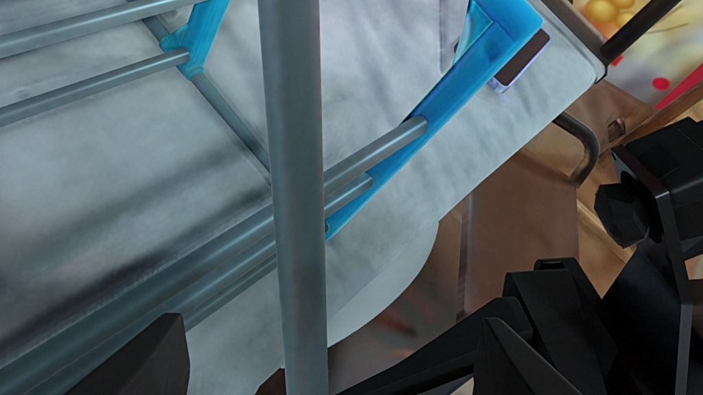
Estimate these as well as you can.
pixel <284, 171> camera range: 14.3 centimetres
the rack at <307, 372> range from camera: 17.6 centimetres
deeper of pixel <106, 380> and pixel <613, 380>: Pixel <613, 380>
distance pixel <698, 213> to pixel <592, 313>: 6.4 centimetres
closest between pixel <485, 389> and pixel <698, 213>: Pixel <485, 389>
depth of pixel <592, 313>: 20.6 centimetres
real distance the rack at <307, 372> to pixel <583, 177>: 74.8 centimetres
